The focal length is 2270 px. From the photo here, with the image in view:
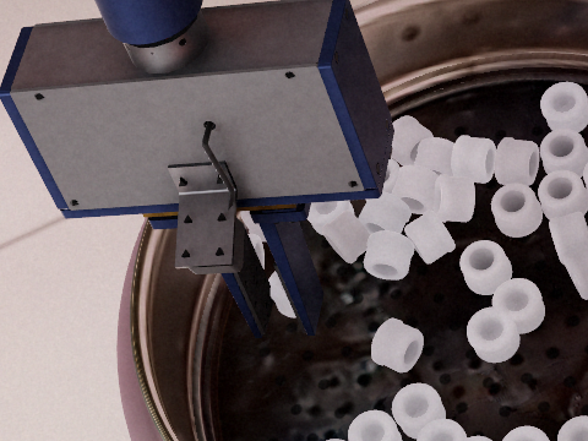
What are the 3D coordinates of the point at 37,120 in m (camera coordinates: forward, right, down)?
(0.999, -0.113, -0.044)

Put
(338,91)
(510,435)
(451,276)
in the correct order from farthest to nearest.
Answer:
(451,276) → (510,435) → (338,91)

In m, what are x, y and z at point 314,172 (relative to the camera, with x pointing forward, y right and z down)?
(0.992, 0.009, -0.021)

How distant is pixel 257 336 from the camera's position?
43.36 inches

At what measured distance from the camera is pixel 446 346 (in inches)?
43.86

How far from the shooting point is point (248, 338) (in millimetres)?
1150

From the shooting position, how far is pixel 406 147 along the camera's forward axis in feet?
3.80

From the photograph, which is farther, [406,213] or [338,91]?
[406,213]

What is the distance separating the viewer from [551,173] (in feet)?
3.70

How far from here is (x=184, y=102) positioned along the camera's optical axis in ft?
3.19

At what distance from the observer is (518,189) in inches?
44.39

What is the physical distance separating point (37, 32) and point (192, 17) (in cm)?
9.4

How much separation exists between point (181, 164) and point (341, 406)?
0.18 meters

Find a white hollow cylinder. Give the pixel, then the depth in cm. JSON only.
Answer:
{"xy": [395, 249], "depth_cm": 112.9}

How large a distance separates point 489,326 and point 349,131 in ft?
0.56

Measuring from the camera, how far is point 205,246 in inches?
39.50

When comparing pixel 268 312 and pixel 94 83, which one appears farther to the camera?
pixel 268 312
